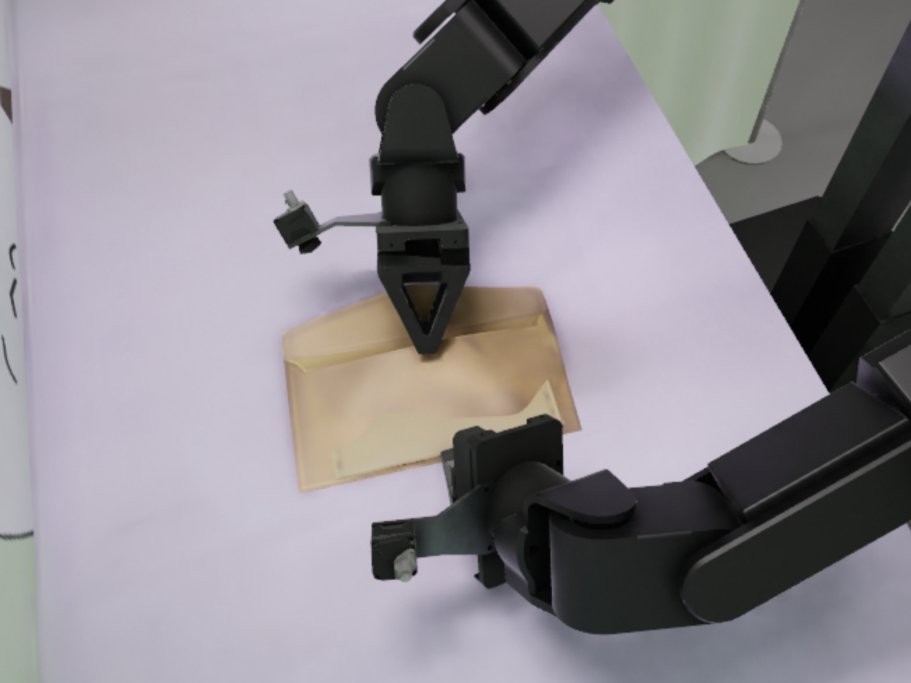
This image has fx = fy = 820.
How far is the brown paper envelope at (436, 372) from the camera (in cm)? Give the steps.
Real span ≈ 21.5 cm
Edges: (289, 405), (558, 345)
Span in the image = √((558 - 289)² + (405 - 345)²) = 276 px
Distance from the camera = focal length · real span / span in the image = 820 · 21.5 / 276 = 63.9 cm
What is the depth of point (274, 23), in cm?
86.7
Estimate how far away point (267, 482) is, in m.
0.606
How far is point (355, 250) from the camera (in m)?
0.716
